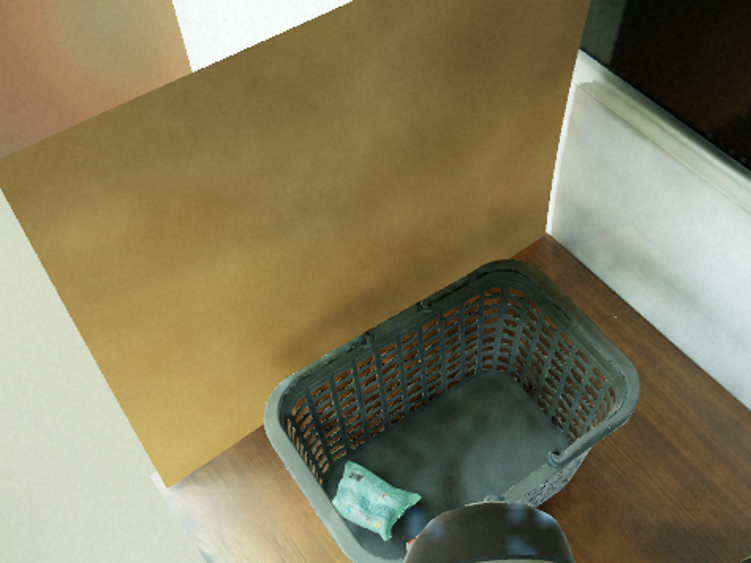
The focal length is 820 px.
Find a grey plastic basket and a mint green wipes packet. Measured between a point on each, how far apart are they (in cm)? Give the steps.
Grey plastic basket: pixel (448, 434), depth ≈ 128.9 cm
Mint green wipes packet: pixel (359, 487), depth ≈ 120.1 cm
Gap across the image ≈ 14.3 cm
Depth gap = 128.9 − 120.1 = 8.8 cm
Distance = √(gap across the image² + depth gap²) = √(14.3² + 8.8²) = 16.8 cm
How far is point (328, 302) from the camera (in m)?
1.227
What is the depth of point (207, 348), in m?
1.101
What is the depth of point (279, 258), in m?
1.075
